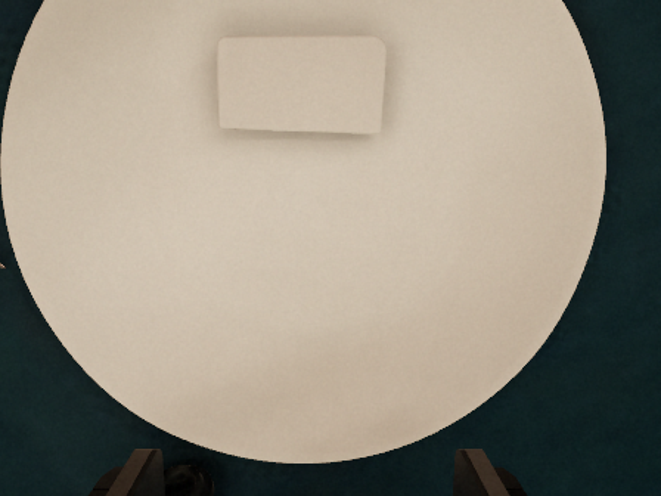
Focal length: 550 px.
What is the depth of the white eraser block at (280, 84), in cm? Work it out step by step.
Actual size ≈ 5.6 cm
Edges: (216, 84), (384, 84)
Size in the image = 384 - 216 = 168 px
Distance = focal length × actual size / size in the image = 550 × 5.6 / 168 = 18.3 cm
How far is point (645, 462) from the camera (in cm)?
24.2
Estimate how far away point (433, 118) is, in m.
0.200
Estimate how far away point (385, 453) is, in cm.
24.0
